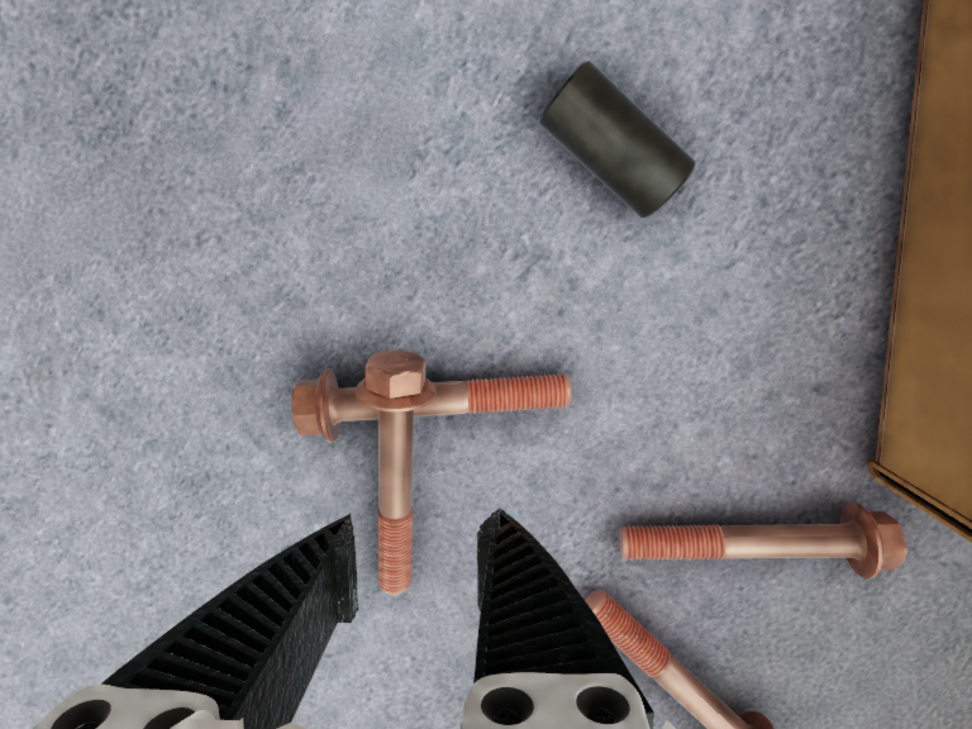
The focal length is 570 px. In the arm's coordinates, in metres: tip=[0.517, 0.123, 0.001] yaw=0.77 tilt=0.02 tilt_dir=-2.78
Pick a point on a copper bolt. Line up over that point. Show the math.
Copper bolt: pixel (391, 375)
Where the gripper would land: (476, 470)
Error right in the picture ~ -0.019 m
Error up in the picture ~ 0.035 m
Picture right, in the arm's axes = (cos(yaw), sin(yaw)) = (cos(0.77), sin(0.77)) = (0.718, 0.696)
Picture up, in the arm's axes = (-sin(yaw), cos(yaw)) = (-0.696, 0.718)
Move = error right * picture right + error up * picture up = -0.019 * (0.718, 0.696) + 0.035 * (-0.696, 0.718) = (-0.038, 0.012) m
Goal = tip + move = (0.517, 0.123) + (-0.038, 0.012) = (0.479, 0.135) m
Length of the move = sqrt((-0.038)**2 + 0.012**2) = 0.040 m
Lined up already (within 0.02 m)? 0.040 >= 0.02, so no
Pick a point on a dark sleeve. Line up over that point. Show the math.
Dark sleeve: pixel (599, 128)
Where the gripper would land: (476, 470)
Error right in the picture ~ 0.028 m
Error up in the picture ~ 0.091 m
Picture right, in the arm's axes = (cos(yaw), sin(yaw)) = (cos(0.77), sin(0.77)) = (0.718, 0.696)
Picture up, in the arm's axes = (-sin(yaw), cos(yaw)) = (-0.696, 0.718)
Move = error right * picture right + error up * picture up = 0.028 * (0.718, 0.696) + 0.091 * (-0.696, 0.718) = (-0.043, 0.085) m
Goal = tip + move = (0.517, 0.123) + (-0.043, 0.085) = (0.474, 0.208) m
Length of the move = sqrt((-0.043)**2 + 0.085**2) = 0.095 m
Lined up already (within 0.02 m)? 0.095 >= 0.02, so no
